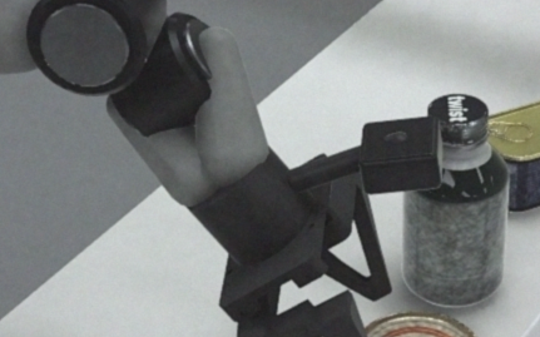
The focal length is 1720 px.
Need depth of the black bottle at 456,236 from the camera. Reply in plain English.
Roughly 41.2 in.
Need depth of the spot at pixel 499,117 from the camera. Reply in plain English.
Roughly 46.5 in.
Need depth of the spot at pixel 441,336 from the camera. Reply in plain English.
Roughly 40.2 in.
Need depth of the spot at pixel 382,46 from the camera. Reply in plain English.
Roughly 53.4 in.
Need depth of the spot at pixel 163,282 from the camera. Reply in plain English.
Roughly 44.0 in.
